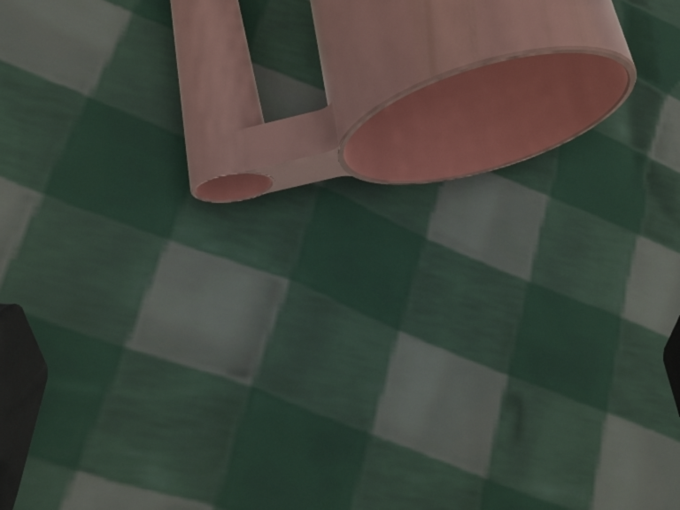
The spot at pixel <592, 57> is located 12.1 centimeters from the end effector's fingertips.
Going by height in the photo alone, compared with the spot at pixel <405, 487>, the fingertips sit higher.
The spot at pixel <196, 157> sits 9.0 centimeters from the gripper's fingertips.
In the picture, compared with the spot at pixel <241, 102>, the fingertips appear lower.
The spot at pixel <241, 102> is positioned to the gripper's left.
